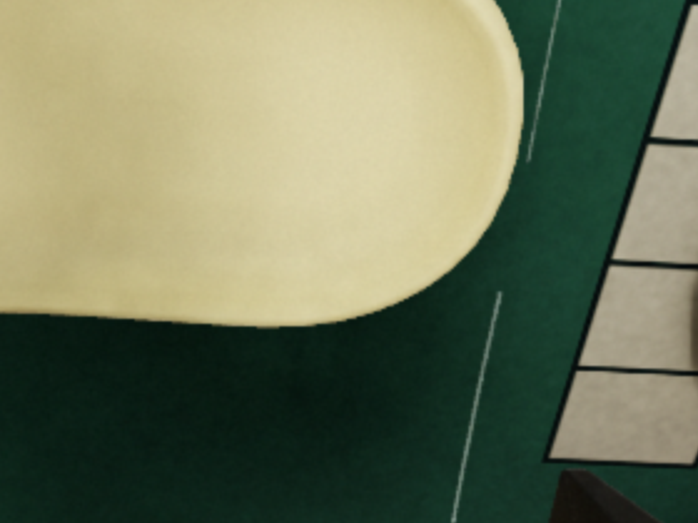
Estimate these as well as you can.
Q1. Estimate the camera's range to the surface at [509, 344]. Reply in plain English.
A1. The camera is 251 millimeters from the surface at [509, 344].

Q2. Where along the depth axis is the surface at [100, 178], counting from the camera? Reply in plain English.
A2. The camera is 198 millimeters from the surface at [100, 178].

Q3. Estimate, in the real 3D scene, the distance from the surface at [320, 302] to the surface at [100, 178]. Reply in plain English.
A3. Around 52 millimeters, point to point.

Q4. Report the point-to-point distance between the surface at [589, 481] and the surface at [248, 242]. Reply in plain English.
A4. My estimate is 110 millimeters.

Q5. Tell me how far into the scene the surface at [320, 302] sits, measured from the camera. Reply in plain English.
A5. Close to 209 millimeters.

